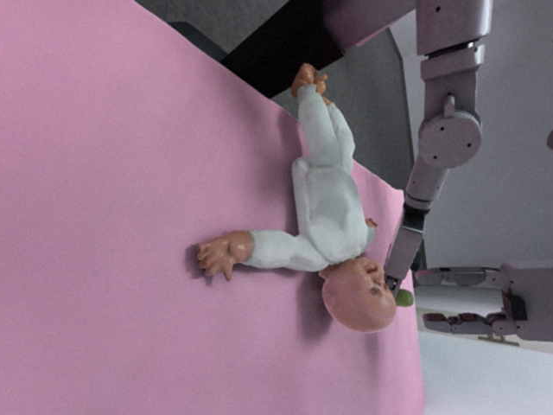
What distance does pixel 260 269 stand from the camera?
0.33m

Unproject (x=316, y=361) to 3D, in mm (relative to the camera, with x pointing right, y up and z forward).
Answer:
(70, -267, 404)

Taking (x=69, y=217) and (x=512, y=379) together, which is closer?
(x=69, y=217)

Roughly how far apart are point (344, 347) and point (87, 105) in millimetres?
556

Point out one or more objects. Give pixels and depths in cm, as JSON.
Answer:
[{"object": "baby doll", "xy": [318, 245], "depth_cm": 35.9}]

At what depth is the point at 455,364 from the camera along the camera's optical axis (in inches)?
46.83

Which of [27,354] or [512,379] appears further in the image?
[512,379]

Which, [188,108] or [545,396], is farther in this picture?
[545,396]

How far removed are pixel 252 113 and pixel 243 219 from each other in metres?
0.17

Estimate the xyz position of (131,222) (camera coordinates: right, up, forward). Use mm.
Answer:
(-133, -14, 221)

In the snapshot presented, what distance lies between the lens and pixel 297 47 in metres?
0.62

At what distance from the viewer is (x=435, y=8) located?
25.6cm

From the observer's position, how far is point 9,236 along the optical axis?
0.16m

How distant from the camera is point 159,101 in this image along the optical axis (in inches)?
10.04

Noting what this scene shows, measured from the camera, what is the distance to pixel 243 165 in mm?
334

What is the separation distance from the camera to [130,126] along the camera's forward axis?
231mm

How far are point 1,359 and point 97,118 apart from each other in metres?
0.19

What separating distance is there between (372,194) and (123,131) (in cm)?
67.5
